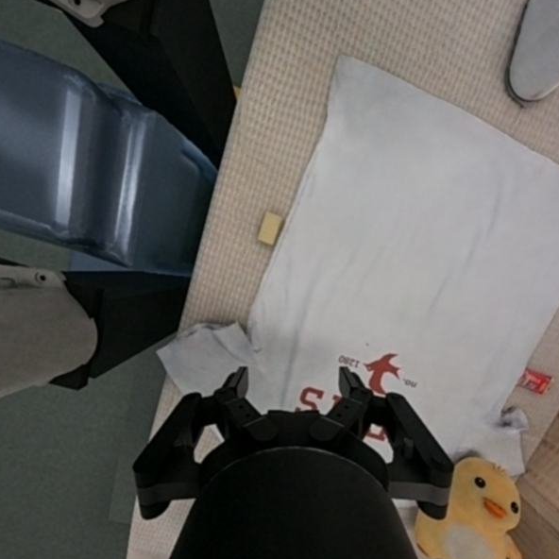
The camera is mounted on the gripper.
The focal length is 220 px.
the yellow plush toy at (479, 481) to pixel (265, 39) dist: 72.5 cm.
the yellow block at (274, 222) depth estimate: 33.7 cm.
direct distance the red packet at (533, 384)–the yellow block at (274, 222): 53.4 cm.
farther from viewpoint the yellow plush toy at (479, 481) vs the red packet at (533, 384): The red packet.
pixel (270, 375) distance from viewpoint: 35.2 cm.
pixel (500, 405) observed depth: 33.6 cm.
